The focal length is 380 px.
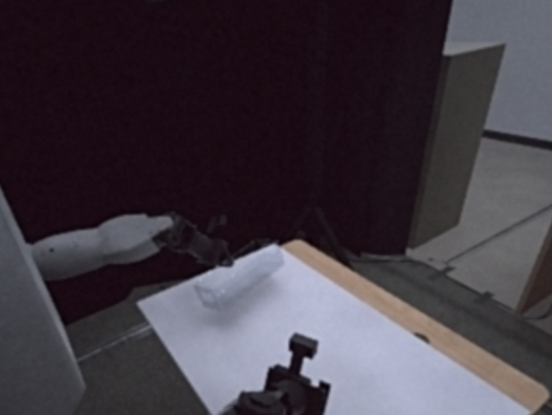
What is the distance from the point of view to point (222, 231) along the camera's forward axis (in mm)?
2209

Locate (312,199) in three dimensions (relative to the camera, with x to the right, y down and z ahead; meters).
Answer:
(0.198, -0.025, 2.197)

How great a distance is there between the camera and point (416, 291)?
2086 mm

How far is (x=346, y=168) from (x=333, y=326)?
149.6 centimetres

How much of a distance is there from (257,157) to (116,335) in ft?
3.967

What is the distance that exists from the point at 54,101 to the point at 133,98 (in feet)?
1.100

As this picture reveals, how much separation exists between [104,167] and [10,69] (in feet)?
1.793

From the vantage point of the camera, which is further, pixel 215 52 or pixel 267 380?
pixel 215 52

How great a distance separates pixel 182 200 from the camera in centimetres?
201.1

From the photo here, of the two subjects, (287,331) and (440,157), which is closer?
(287,331)

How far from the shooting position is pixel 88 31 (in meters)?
1.613

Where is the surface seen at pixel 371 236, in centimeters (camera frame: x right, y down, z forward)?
(57.3, 19.9, 237.3)

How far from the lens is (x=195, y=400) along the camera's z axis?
146.4 centimetres

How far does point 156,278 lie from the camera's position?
7.138 ft

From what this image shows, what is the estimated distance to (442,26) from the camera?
1882 mm

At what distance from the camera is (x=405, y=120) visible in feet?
6.752

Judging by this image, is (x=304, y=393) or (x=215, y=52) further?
(x=215, y=52)
